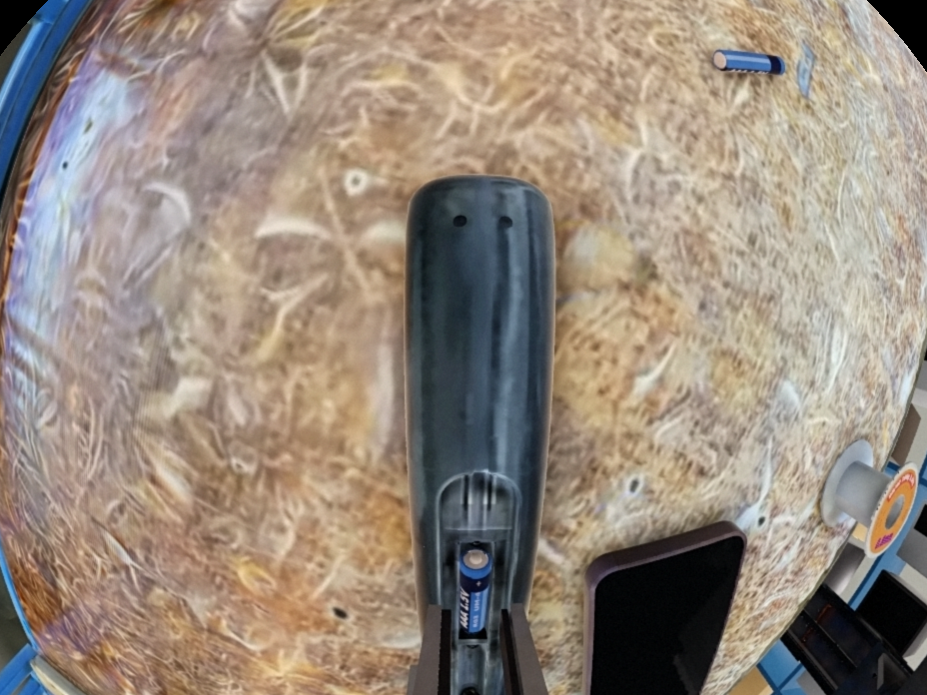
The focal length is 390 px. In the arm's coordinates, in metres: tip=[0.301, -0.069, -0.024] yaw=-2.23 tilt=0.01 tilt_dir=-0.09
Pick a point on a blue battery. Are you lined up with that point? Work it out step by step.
Blue battery: pixel (473, 593)
Spot straight below the gripper: (474, 602)
Offset right in the picture: about -0.001 m
Offset up in the picture: about 0.006 m
Picture right, in the arm's axes = (cos(yaw), sin(yaw)) = (cos(-2.23), sin(-2.23)) = (-0.612, -0.790)
Picture up, in the arm's axes = (-sin(yaw), cos(yaw)) = (0.790, -0.612)
Move = offset right * picture right + offset up * picture up = -0.001 * (-0.612, -0.790) + 0.006 * (0.790, -0.612) = (0.005, -0.003) m
Target = tip + move = (0.301, -0.069) + (0.005, -0.003) = (0.306, -0.072) m
Distance to move = sqrt(0.005^2 + (-0.003)^2) = 0.006 m
Lined up (within 0.02 m)? 0.006 < 0.02, so yes
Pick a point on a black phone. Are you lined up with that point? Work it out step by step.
Black phone: pixel (631, 619)
Spot straight below the gripper: (474, 602)
Offset right in the picture: about 0.071 m
Offset up in the picture: about -0.031 m
Picture right, in the arm's axes = (cos(yaw), sin(yaw)) = (cos(-2.23), sin(-2.23)) = (-0.612, -0.790)
Picture up, in the arm's axes = (-sin(yaw), cos(yaw)) = (0.790, -0.612)
Move = offset right * picture right + offset up * picture up = 0.071 * (-0.612, -0.790) + (-0.031) * (0.790, -0.612) = (-0.068, -0.037) m
Target = tip + move = (0.301, -0.069) + (-0.068, -0.037) = (0.233, -0.106) m
Distance to move = sqrt((-0.068)^2 + (-0.037)^2) = 0.077 m
Lined up (within 0.02 m)? 0.077 >= 0.02, so no
